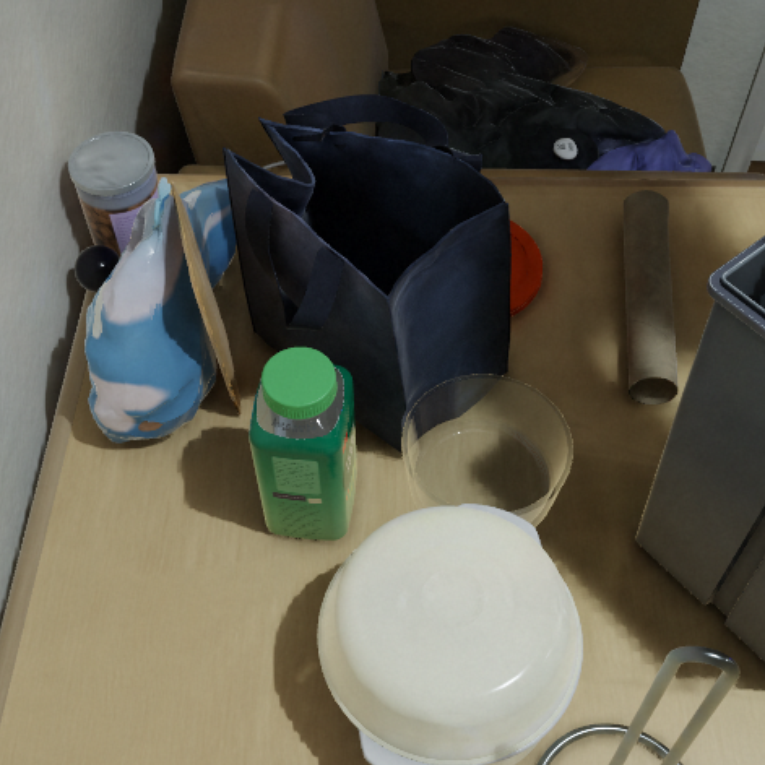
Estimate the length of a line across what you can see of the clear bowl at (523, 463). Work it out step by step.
Actual span ≈ 14.9 cm
Edges: (402, 433), (571, 459)
Span in the image = √((571 − 402)² + (459 − 433)²) = 171 px
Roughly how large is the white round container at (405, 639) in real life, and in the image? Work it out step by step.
Actual span ≈ 18.9 cm
Edges: (359, 546), (544, 731)
Span in the image = √((544 − 359)² + (731 − 546)²) = 262 px
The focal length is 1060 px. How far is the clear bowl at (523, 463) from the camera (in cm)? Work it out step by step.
Depth = focal length × actual span ÷ span in the image = 1060 × 14.9 ÷ 171 = 92.4 cm
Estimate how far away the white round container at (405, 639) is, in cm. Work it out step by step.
Depth = focal length × actual span ÷ span in the image = 1060 × 18.9 ÷ 262 = 76.5 cm
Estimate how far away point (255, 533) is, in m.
0.967
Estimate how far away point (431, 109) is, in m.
1.559
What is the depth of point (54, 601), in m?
0.930
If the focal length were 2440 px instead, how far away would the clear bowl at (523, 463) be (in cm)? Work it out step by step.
Depth = focal length × actual span ÷ span in the image = 2440 × 14.9 ÷ 171 = 212.6 cm
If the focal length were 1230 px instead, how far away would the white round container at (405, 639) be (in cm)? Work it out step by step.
Depth = focal length × actual span ÷ span in the image = 1230 × 18.9 ÷ 262 = 88.7 cm
